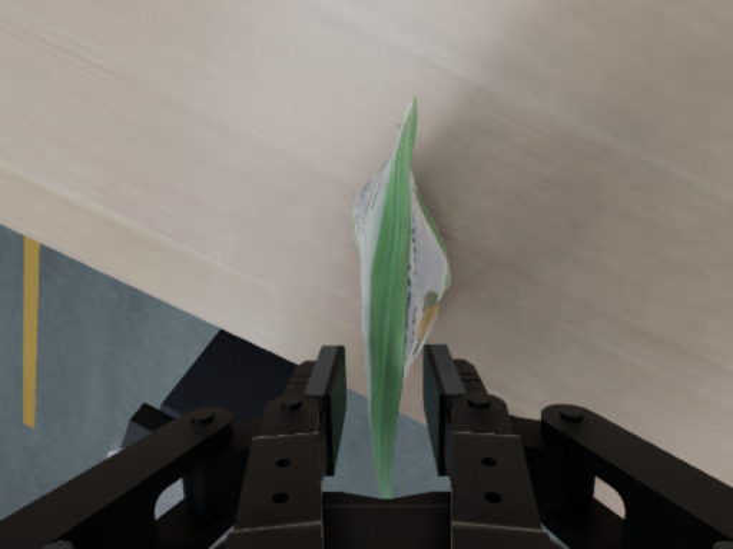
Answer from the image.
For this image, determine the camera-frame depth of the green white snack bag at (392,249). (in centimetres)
15.2 centimetres.
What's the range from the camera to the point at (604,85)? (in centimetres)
24.7 centimetres.
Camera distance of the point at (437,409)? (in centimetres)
12.4 centimetres.
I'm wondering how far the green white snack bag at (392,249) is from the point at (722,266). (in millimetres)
227 millimetres.
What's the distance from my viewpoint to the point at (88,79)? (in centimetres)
30.9 centimetres.
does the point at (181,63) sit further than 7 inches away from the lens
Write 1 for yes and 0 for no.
1
